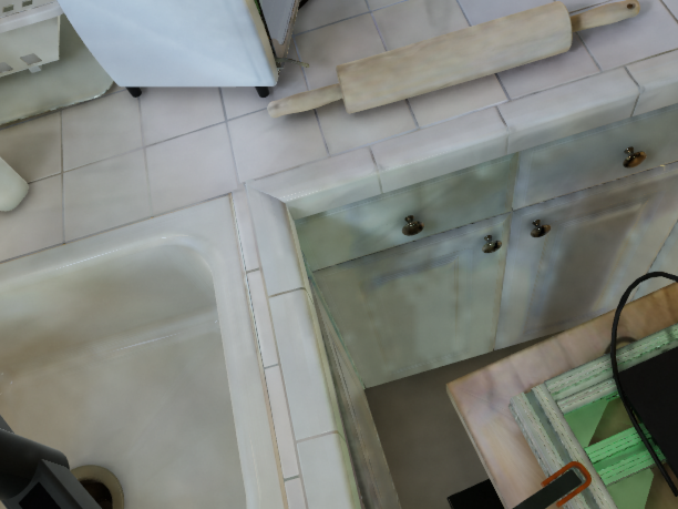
is the wooden rolling pin @ column 357, row 82 more distant from the lens than the cabinet door @ column 409, row 292
a: Yes
b: No
b
Of the point at column 363, row 91 and the point at column 526, row 190, which is a longer way from the camera?
a: the point at column 526, row 190
b: the point at column 363, row 91
a
The point at column 284, row 440 is how far from the camera?
a: 23.5 inches
b: 106.3 inches
c: 38.8 inches
d: 64.3 inches
a
Depth order question: does the point at column 264, row 472 come after the point at column 187, row 95 going away from the camera?
a: No
b: Yes
a
What's the distance from my viewpoint to the point at column 627, row 165?
a: 32.6 inches
b: 55.7 inches
a
